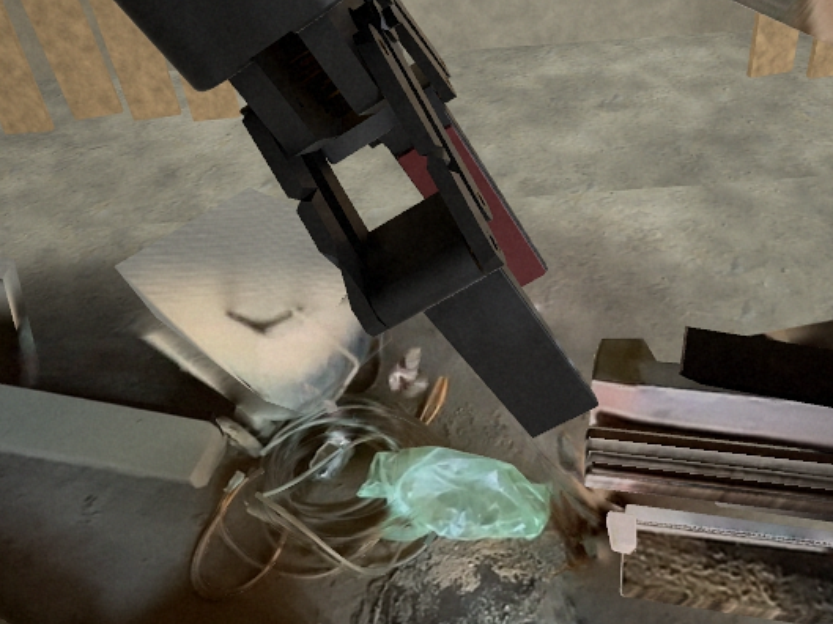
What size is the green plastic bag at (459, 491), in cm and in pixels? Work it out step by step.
True size ≈ 29.9 cm
Endpoints: (395, 491), (540, 493)
Apparent size = √((540 - 395)² + (493 - 491)²) = 145 px
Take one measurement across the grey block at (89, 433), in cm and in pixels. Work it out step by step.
True size ≈ 18.3 cm
Endpoints: (81, 480), (97, 396)
Apparent size = √((97 - 81)² + (480 - 396)²) = 86 px
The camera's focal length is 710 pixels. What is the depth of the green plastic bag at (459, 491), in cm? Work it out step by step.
Distance = focal length · true size / apparent size = 710 · 29.9 / 145 = 146.4 cm
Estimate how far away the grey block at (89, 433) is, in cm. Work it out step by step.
Distance = focal length · true size / apparent size = 710 · 18.3 / 86 = 151.1 cm
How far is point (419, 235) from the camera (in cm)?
15.8
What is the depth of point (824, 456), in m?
0.330
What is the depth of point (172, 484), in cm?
148.5
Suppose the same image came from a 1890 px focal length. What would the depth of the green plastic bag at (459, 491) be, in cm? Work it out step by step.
Distance = focal length · true size / apparent size = 1890 · 29.9 / 145 = 389.7 cm
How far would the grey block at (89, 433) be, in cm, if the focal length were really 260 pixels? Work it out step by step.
Distance = focal length · true size / apparent size = 260 · 18.3 / 86 = 55.3 cm
